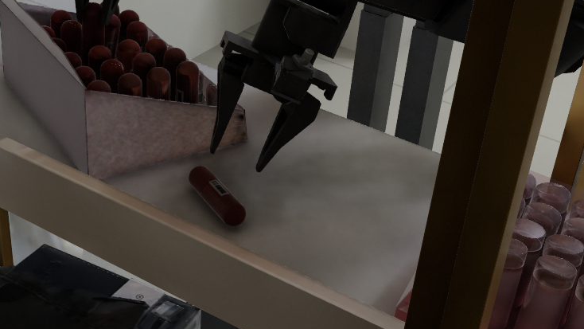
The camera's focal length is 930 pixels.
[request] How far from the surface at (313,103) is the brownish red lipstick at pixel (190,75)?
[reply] 136 mm
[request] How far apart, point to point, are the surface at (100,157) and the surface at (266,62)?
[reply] 176 mm
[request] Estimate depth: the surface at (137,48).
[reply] 893 mm
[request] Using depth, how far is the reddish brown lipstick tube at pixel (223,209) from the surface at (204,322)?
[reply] 1063 mm
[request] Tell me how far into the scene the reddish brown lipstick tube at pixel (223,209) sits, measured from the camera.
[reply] 788 mm
